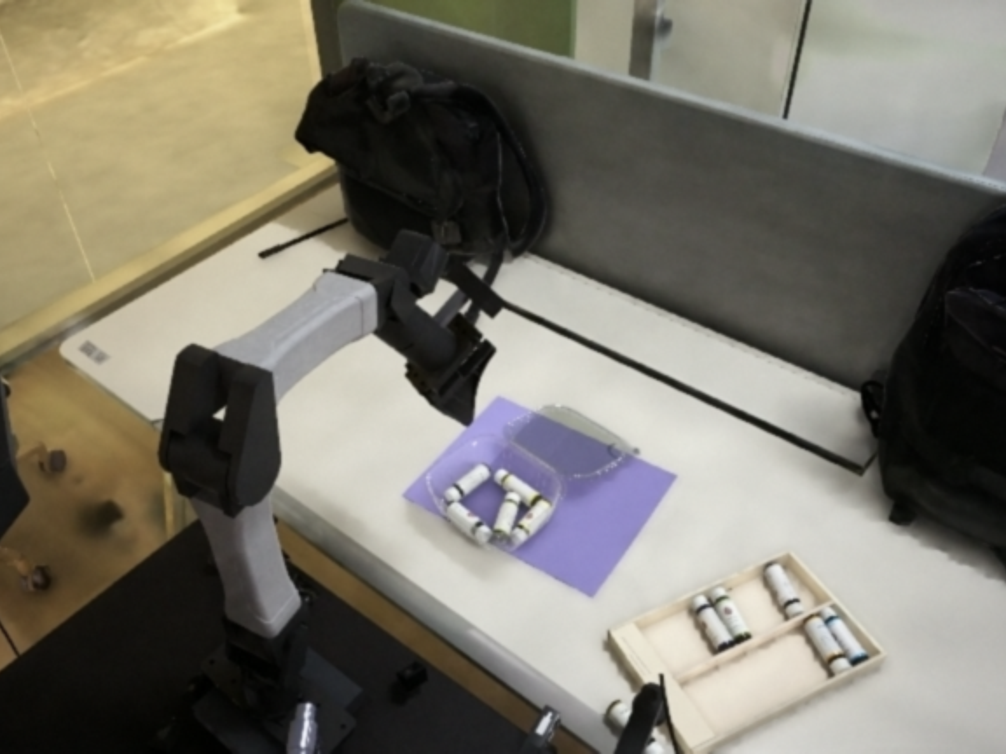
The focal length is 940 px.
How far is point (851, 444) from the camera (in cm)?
143.7
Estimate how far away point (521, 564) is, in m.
1.30
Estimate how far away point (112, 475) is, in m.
2.47
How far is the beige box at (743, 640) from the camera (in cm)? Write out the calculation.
Real size: about 18.9 cm
Opposite edges: (714, 581), (781, 715)
Apparent size = sqrt((781 - 714)^2 + (715 - 581)^2) = 150 px
Depth = focal length * real size / apparent size = 940 * 18.9 / 150 = 118.4 cm
